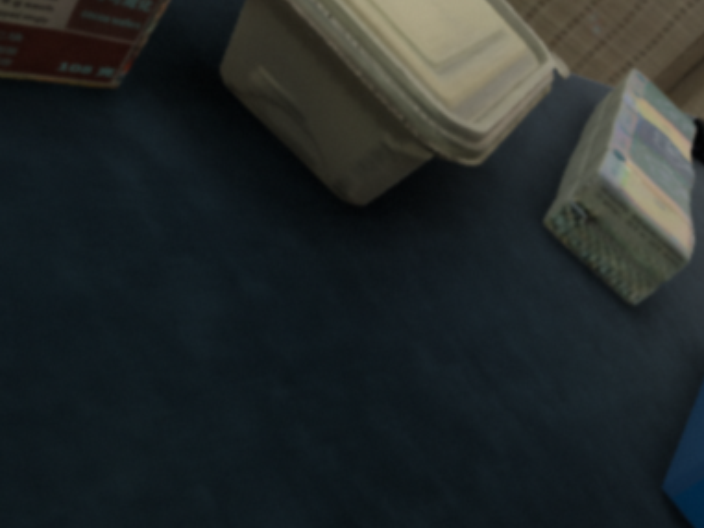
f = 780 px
In this photo, does the point at column 682, row 255 lie less than 50 cm from the point the shot was taken from? (yes/no) -> yes
Which object lies further away from the lens, the point at column 590, row 198 or the point at column 309, row 52? -> the point at column 590, row 198
What's the distance from my viewpoint to the point at column 30, row 76? [centimetres] -> 24.4 cm
Could you estimate how far the point at column 400, row 39 is from the camera? [centimetres] -> 28.2 cm
What distance is the point at column 339, row 17 from the camera at? [centimetres] -> 26.0 cm
Estimate the distance between the camera and the point at column 145, row 4. [centimetres] -> 24.2 cm
